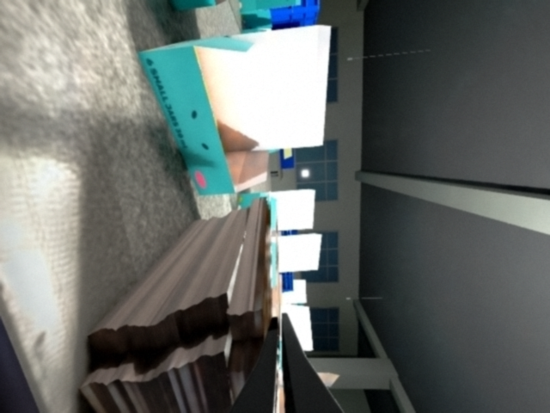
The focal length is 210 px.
**Question:** What's the camera depth reading for the teal box seen at (285, 89)? Report lengths in inches.
**Answer:** About 14.4 in

**Question:** Out of the point at (76, 346) and the point at (246, 169), which is closer in?
**Answer:** The point at (76, 346)

**Question:** I'd like the distance from the camera to the point at (70, 158). Report lengths in inches.
**Answer:** About 5.7 in

**Question:** Where along the depth axis is the point at (173, 200), counting from the camera? Report lengths in inches.
**Answer:** About 10.6 in

**Question:** Give the depth of the point at (77, 76) relative to the camera. Report lengths in inches.
**Answer:** About 6.1 in

